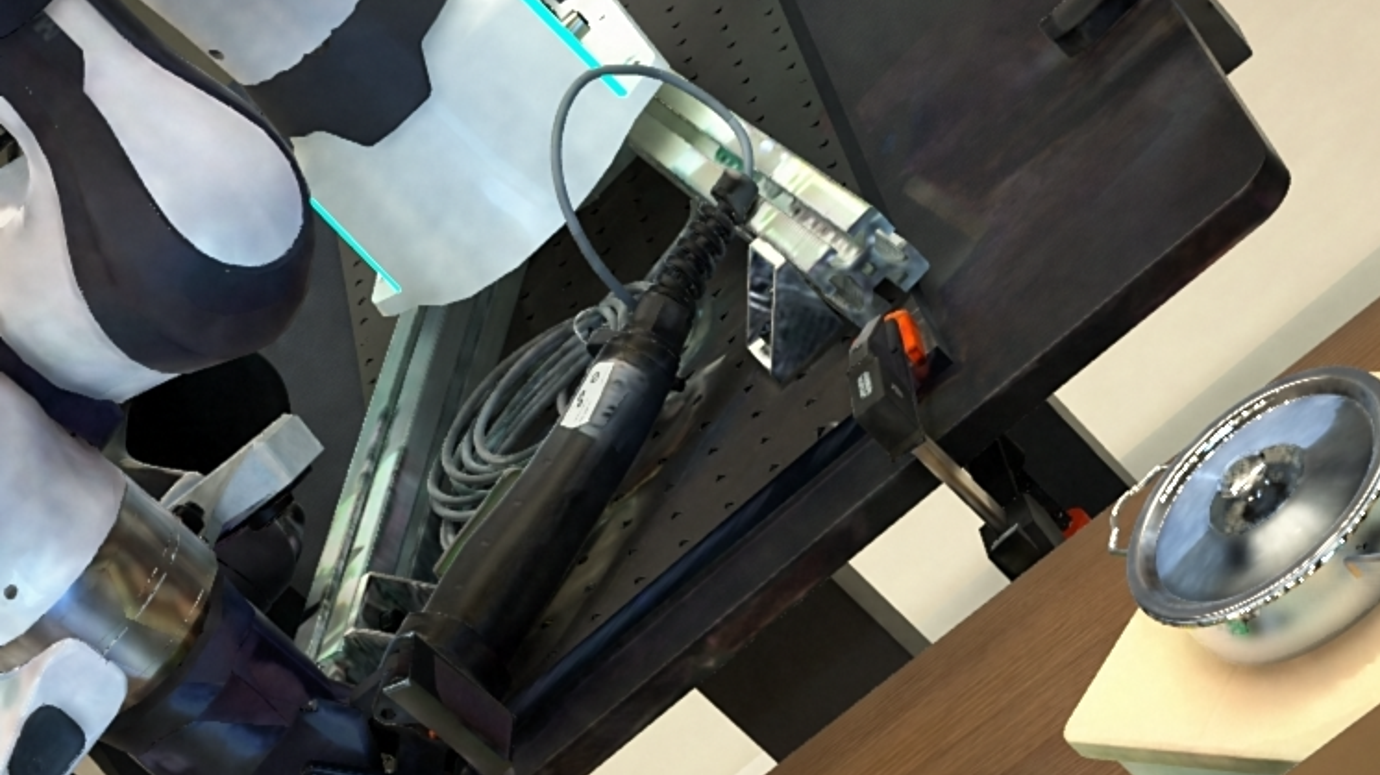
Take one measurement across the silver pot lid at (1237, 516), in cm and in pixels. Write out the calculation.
True size ~ 9.8 cm
Edges: (1145, 609), (1377, 377)
Size in the image = sqrt((1377 - 1145)**2 + (609 - 377)**2) = 328 px
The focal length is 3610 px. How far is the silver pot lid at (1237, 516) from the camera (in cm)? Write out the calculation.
Distance = focal length * true size / size in the image = 3610 * 9.8 / 328 = 107.9 cm
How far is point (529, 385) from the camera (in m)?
1.703
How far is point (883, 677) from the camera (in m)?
1.614
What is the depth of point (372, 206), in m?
1.692
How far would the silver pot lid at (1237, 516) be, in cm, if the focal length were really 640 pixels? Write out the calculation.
Distance = focal length * true size / size in the image = 640 * 9.8 / 328 = 19.1 cm
